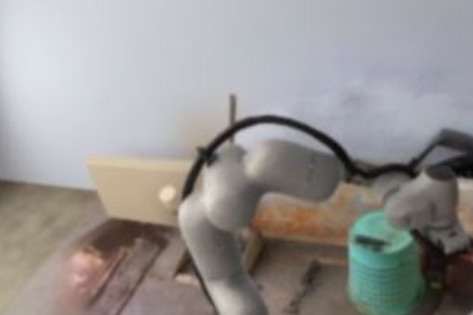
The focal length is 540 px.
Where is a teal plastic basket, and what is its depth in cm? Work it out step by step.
Location: (369, 280)
Edges: (349, 263), (420, 263)
Size in the image = 420 - 349 = 71 px
Real size ≈ 21.0 cm
Distance = focal length × real size / size in the image = 540 × 21.0 / 71 = 159.7 cm
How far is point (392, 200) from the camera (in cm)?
117.2
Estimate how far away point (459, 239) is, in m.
1.194
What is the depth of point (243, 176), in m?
1.053
